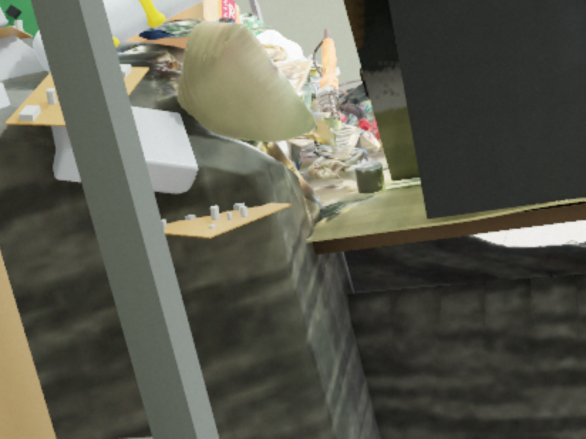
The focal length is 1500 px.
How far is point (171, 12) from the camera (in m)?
2.195
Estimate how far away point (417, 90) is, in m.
2.079
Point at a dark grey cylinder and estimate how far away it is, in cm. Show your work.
Position in the image: (374, 181)
Endpoints: (367, 162), (372, 193)
Size in the image = √((372 - 367)² + (193 - 162)²) = 31 px
Actual size ≈ 4.9 cm
Distance = focal length · actual size / size in the image = 1500 · 4.9 / 31 = 237.1 cm
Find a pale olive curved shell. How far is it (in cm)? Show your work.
Position in the image: (236, 98)
Endpoints: (190, 32), (270, 142)
Size in the image = √((270 - 190)² + (142 - 32)²) = 136 px
Actual size ≈ 19.4 cm
Distance = focal length · actual size / size in the image = 1500 · 19.4 / 136 = 214.0 cm
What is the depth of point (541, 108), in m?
2.043
